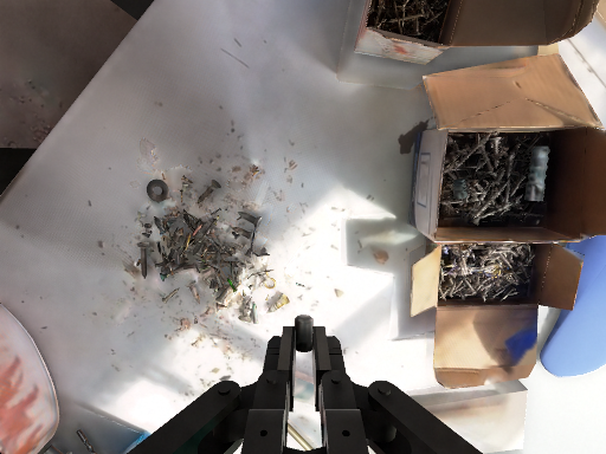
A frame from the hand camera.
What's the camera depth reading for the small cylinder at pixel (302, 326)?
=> ~176 mm.
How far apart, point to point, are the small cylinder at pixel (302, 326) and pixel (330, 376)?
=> ~40 mm.
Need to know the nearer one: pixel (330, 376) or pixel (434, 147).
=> Pixel (330, 376).
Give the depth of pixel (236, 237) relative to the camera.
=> ~313 mm.
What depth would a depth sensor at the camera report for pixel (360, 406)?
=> ~132 mm.
